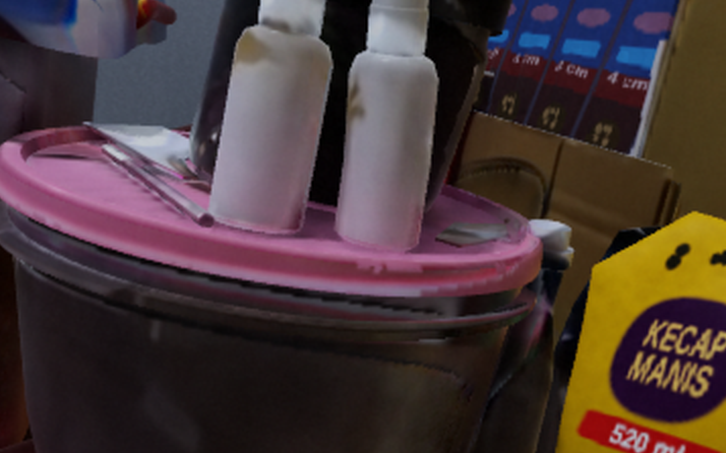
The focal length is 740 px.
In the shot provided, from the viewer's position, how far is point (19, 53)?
0.352 meters

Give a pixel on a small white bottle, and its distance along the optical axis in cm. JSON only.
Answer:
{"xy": [385, 155], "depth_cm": 25.8}

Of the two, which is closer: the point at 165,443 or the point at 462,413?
the point at 165,443

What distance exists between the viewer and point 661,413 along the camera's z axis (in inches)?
10.98

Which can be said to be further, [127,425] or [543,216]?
[543,216]

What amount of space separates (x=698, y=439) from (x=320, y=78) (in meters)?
0.196

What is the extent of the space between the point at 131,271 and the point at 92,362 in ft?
0.130

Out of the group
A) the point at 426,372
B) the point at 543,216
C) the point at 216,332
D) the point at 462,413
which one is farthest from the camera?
the point at 543,216

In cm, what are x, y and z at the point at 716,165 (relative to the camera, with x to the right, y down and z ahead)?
(20.4, -3.6, 40.3)

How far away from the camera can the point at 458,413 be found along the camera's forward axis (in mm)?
287

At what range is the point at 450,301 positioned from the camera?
0.830 feet

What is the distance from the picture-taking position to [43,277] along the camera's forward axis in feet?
0.861

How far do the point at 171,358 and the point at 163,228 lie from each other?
4.4 centimetres

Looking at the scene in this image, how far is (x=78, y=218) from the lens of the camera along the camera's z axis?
0.779ft

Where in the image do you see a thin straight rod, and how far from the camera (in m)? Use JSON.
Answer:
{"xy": [139, 171], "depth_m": 0.300}

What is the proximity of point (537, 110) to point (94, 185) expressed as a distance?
1.261 feet

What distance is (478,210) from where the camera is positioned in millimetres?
384

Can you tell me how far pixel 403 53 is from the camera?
25.6 centimetres

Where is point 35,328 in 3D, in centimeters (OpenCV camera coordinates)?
(-11.2, 3.6, 27.4)
